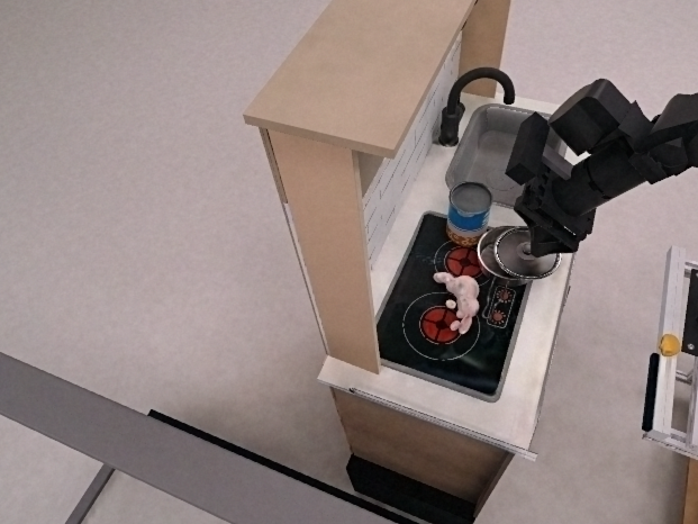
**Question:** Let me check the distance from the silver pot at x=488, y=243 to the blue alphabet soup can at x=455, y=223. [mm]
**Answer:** 69 millimetres

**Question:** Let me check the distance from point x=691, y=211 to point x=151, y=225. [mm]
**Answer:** 1781 millimetres

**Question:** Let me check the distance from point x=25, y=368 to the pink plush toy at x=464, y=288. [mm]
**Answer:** 519 millimetres

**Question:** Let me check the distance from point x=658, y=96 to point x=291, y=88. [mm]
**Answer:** 2060 millimetres

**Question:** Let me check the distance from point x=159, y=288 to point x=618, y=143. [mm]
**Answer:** 1429 millimetres

